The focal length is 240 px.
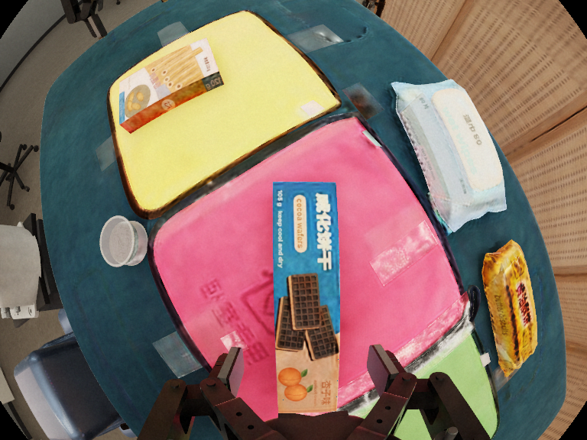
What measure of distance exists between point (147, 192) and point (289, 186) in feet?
0.583

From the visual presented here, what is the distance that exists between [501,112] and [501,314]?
66.2 cm

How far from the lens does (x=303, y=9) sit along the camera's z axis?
30.2cm

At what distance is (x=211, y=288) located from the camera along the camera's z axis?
22.8cm

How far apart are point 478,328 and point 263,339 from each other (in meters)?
0.267

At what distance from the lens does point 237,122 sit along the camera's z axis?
0.258m

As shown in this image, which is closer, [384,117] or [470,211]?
[470,211]

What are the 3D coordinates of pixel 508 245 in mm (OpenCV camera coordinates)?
(262, 31, 205)

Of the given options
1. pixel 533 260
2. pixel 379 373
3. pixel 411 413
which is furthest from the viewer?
pixel 533 260

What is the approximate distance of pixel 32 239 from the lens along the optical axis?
229mm

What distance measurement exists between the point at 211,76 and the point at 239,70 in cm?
4.8

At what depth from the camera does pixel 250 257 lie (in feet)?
0.764

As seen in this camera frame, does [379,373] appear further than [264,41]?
No

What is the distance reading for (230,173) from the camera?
24.7cm

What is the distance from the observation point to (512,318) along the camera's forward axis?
175mm

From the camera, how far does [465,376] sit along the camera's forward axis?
0.661 feet

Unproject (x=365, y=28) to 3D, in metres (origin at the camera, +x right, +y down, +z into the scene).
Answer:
(0.120, -0.318, 0.292)
